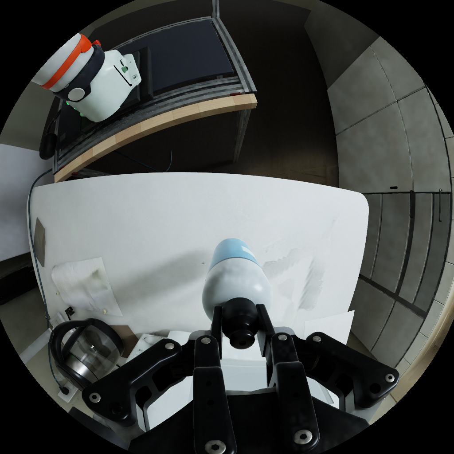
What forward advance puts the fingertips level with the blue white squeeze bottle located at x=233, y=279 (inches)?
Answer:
0.3 inches forward.
